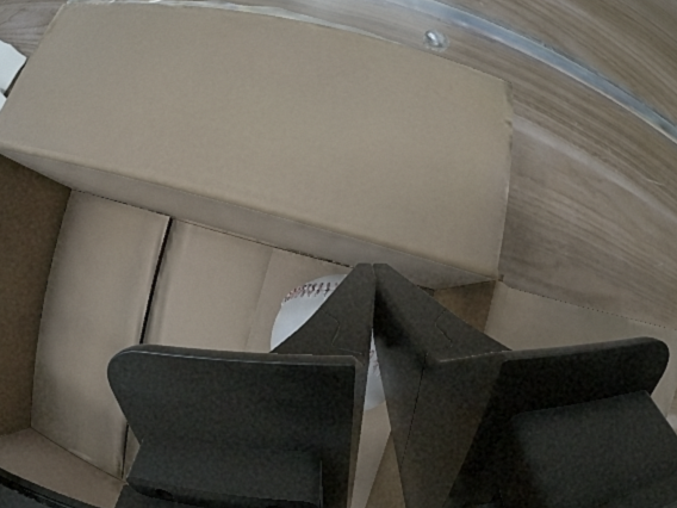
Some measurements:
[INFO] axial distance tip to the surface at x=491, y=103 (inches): 3.1
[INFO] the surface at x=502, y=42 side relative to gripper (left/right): right
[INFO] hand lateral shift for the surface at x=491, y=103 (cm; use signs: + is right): 6.2
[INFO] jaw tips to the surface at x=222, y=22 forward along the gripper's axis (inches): 4.0
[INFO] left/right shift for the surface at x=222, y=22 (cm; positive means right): -6.9
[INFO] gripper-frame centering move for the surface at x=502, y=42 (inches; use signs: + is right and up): 4.8, 3.8
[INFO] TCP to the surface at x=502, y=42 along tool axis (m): 0.214
